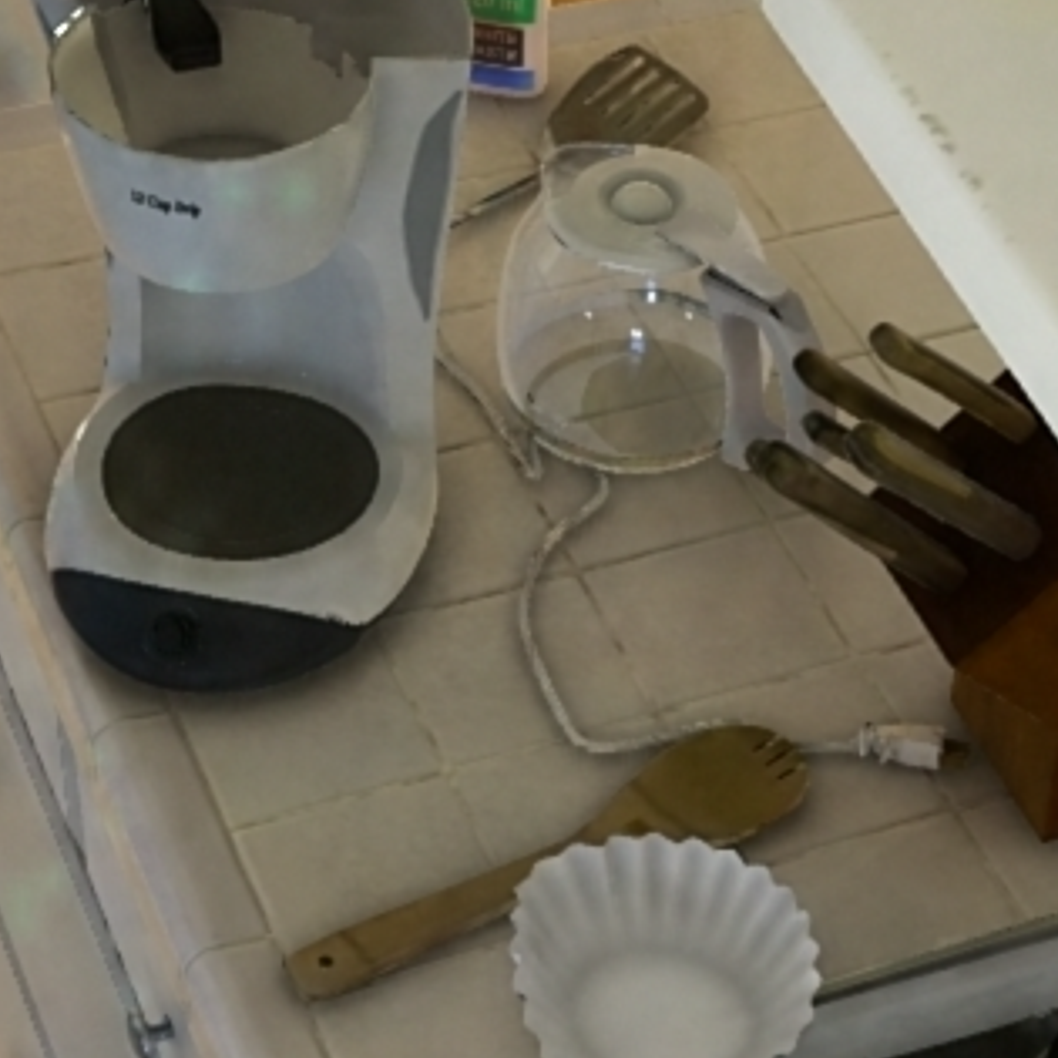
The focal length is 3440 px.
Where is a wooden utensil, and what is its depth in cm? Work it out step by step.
Pixel: (740, 767)
Edges: (282, 962), (802, 754)
Size in pixels = sqrt((802 - 282)^2 + (962 - 754)^2) = 560 px
Physical size ≈ 27.9 cm
Depth = focal length * physical size / size in pixels = 3440 * 27.9 / 560 = 171.4 cm
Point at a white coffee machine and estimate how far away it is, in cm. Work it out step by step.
Pixel: (334, 159)
Edges: (47, 45), (466, 99)
Size in pixels = sqrt((466 - 47)^2 + (99 - 45)^2) = 422 px
Physical size ≈ 19.4 cm
Depth = focal length * physical size / size in pixels = 3440 * 19.4 / 422 = 158.1 cm
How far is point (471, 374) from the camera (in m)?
1.913
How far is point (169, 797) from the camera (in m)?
1.665
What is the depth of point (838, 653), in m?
1.782
